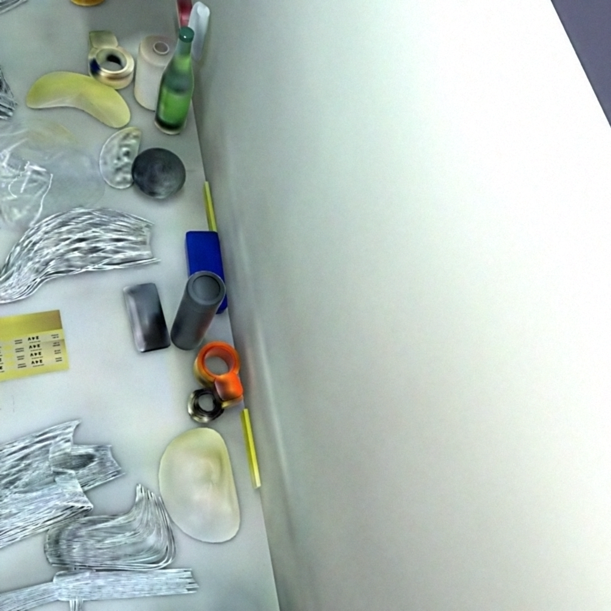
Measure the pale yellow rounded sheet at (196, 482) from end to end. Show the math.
Actual span ≈ 19.9 cm
Edges: (186, 432), (208, 541)
Span in the image = √((208 − 186)² + (541 − 432)²) = 111 px
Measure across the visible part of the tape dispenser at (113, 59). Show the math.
Actual span ≈ 9.9 cm
Edges: (88, 59), (133, 59)
Span in the image = 133 − 88 = 45 px
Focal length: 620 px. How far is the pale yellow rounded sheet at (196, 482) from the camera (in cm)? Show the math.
Distance from the camera = focal length × actual span ÷ span in the image = 620 × 19.9 ÷ 111 = 111.2 cm
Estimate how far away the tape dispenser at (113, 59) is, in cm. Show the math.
Distance from the camera = focal length × actual span ÷ span in the image = 620 × 9.9 ÷ 45 = 136.4 cm
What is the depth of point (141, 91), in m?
1.396
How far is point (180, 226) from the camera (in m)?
1.343
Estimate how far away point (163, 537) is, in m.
1.079
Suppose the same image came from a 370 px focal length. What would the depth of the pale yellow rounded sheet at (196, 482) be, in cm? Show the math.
Distance from the camera = focal length × actual span ÷ span in the image = 370 × 19.9 ÷ 111 = 66.3 cm
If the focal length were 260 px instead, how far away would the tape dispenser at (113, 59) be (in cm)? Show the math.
Distance from the camera = focal length × actual span ÷ span in the image = 260 × 9.9 ÷ 45 = 57.2 cm
